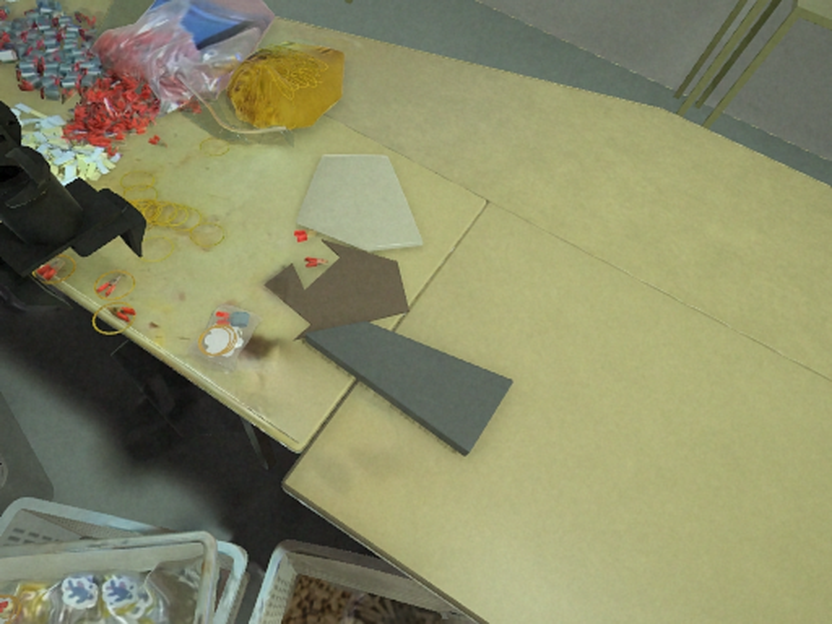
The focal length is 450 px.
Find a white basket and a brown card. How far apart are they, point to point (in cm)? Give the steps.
White basket: pixel (46, 567), depth ≈ 67.1 cm
Brown card: pixel (361, 288), depth ≈ 64.9 cm
Offset in the image plane ≈ 63.4 cm
Depth offset = 67.1 − 64.9 = 2.2 cm
Distance = √(offset in the image plane² + depth offset²) = √(63.4² + 2.2²) = 63.4 cm
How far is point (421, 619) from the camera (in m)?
1.043
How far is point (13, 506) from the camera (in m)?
0.779
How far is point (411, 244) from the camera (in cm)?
70.8
